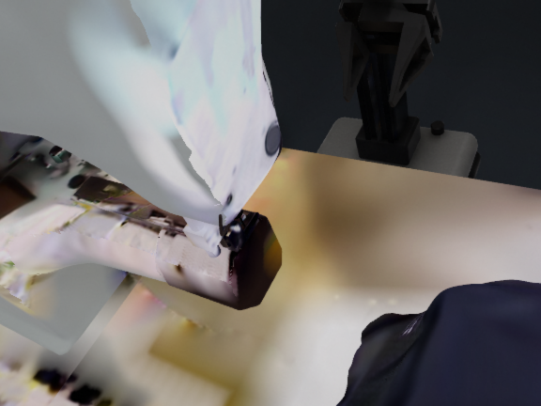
The camera sees point (211, 154) at a depth of 0.221 m.
Point (235, 63) has a depth from the camera of 0.217 m.
In the comparison between point (410, 64) and point (60, 221), the closer to the camera is point (60, 221).
The distance of point (235, 63) from point (410, 64) is about 0.348 m.
